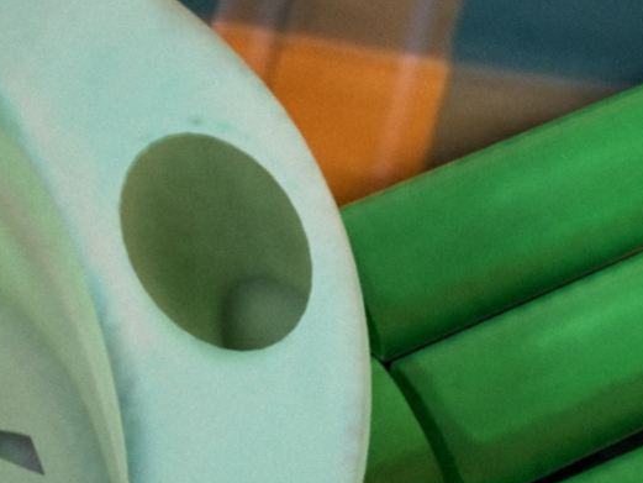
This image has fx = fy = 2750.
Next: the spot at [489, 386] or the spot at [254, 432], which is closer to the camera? The spot at [254, 432]
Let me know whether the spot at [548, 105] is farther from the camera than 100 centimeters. No
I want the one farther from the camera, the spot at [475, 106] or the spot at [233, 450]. The spot at [475, 106]
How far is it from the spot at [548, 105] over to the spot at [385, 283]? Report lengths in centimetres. 6.2 centimeters
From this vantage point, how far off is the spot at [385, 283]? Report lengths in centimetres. 50.8 centimeters
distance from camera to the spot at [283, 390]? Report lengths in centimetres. 30.0 centimeters
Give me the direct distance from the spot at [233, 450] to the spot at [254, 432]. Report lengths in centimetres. 0.3 centimeters
